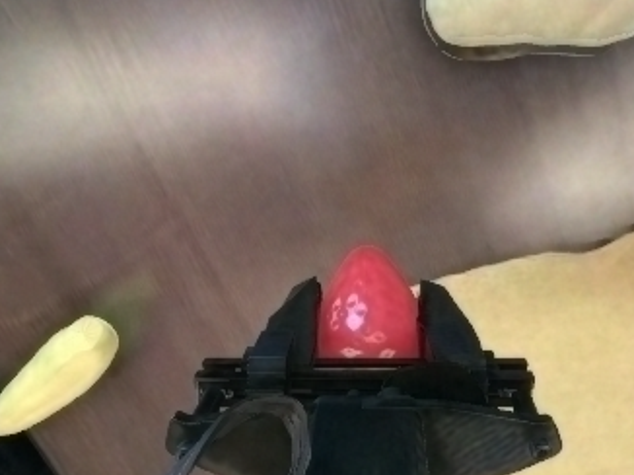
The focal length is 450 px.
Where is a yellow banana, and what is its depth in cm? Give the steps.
Position in the image: (49, 372)
Edge pixels: (31, 360), (71, 400)
Span in the image = √((71 - 31)² + (400 - 360)²) = 57 px
True span ≈ 2.9 cm
Depth = focal length · true span / span in the image = 450 · 2.9 / 57 = 22.9 cm
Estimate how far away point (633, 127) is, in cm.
21.8
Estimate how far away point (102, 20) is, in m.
0.208
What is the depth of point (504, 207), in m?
0.230
